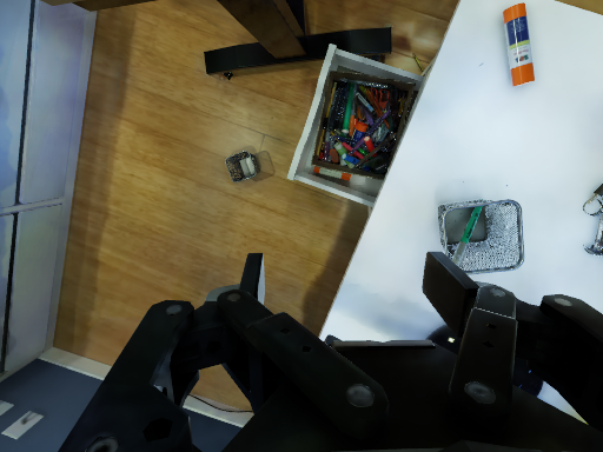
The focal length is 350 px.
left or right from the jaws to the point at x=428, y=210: right
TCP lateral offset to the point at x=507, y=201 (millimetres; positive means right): 259
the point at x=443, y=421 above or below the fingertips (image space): below
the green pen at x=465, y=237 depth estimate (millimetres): 511
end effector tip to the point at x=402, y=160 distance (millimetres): 438
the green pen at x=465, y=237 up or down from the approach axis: down
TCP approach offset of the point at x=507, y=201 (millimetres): 266
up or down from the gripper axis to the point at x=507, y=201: down
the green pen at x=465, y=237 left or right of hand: right
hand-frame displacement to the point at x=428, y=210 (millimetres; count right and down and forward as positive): [210, 89, 387]
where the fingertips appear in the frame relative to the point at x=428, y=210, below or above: below
